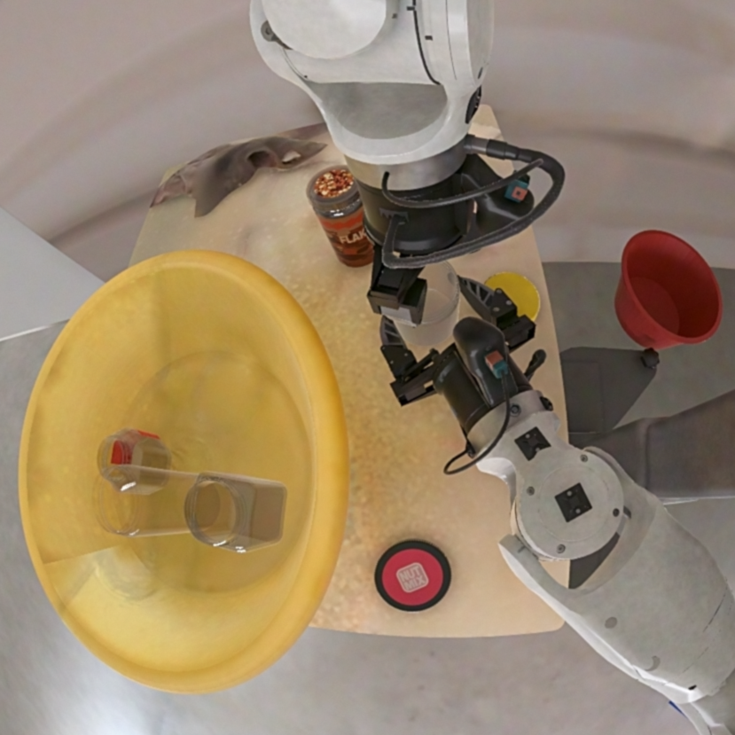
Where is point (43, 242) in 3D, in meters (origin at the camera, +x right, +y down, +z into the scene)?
(-1.235, -0.482, 0.981)

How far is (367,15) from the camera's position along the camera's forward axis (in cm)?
8.4

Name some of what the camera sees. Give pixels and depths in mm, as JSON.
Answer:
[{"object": "grey cloth", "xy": [201, 174], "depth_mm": 599}, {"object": "square jar", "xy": [226, 497], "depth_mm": 390}]

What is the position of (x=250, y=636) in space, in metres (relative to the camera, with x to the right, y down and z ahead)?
(-0.097, 0.226, 0.244)

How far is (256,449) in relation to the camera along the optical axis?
0.42 meters

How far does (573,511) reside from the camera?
0.650 ft

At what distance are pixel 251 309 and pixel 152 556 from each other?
36.6cm

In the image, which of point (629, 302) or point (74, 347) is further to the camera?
point (629, 302)

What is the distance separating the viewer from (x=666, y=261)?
37.44 inches

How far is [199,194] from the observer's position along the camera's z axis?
1.962 feet

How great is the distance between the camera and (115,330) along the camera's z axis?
418 mm

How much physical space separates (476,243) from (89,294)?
1.86 m

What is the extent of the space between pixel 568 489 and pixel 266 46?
0.964 feet

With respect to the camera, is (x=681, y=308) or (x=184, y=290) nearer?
(x=184, y=290)

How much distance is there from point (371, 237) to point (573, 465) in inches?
8.29

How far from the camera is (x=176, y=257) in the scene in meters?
0.36

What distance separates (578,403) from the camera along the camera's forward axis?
943mm

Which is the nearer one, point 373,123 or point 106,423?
point 373,123
